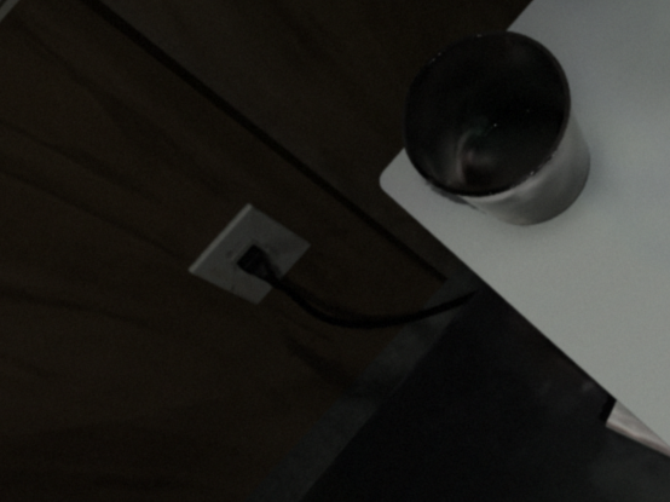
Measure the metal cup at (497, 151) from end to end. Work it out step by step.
Physical span ≈ 8.7 cm
Endpoints: (461, 37), (520, 224)
Apparent span = √((520 − 461)² + (224 − 37)²) = 196 px
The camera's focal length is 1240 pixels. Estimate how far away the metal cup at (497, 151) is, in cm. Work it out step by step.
Distance from the camera = focal length × physical span / apparent span = 1240 × 8.7 / 196 = 55.0 cm
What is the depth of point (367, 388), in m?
1.584
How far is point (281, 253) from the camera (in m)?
1.213
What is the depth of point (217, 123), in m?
1.005
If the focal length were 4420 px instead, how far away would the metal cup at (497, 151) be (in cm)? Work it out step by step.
Distance from the camera = focal length × physical span / apparent span = 4420 × 8.7 / 196 = 196.2 cm
